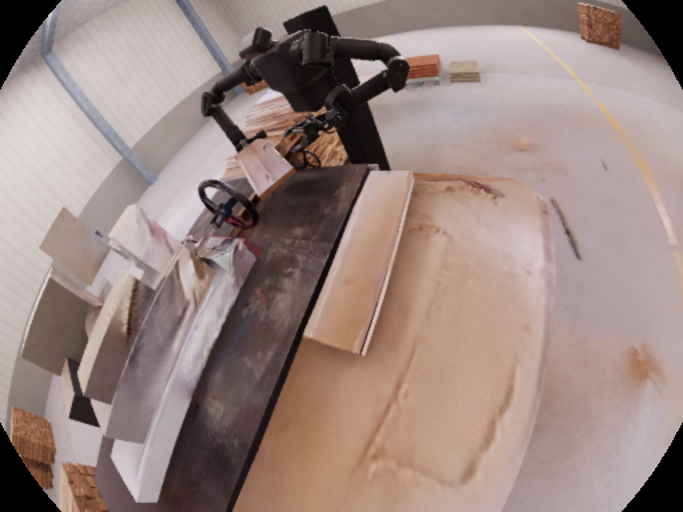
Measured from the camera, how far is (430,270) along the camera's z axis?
0.60 meters

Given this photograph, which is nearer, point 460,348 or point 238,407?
point 460,348

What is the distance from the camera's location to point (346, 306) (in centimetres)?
56.1

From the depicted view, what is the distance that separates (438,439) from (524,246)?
472mm

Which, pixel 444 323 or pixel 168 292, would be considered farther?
pixel 168 292

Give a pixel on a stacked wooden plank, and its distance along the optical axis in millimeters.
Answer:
(272, 114), 1676 millimeters

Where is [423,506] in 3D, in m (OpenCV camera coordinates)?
(0.155, 0.473, 0.315)

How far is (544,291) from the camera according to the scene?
0.45m

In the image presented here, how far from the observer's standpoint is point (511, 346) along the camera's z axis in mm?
428

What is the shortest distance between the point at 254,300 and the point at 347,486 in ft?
1.86

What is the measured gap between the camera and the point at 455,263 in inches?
22.87

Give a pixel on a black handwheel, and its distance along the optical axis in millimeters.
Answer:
(218, 218), 711 millimeters

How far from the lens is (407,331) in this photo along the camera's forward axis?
542 millimetres

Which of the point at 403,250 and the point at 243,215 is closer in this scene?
the point at 403,250

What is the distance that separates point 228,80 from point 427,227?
3.856 feet

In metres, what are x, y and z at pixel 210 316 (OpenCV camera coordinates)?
(-0.367, 0.170, 0.655)

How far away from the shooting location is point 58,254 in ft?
1.97

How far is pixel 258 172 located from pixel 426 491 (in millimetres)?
1011

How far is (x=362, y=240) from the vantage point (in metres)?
0.65
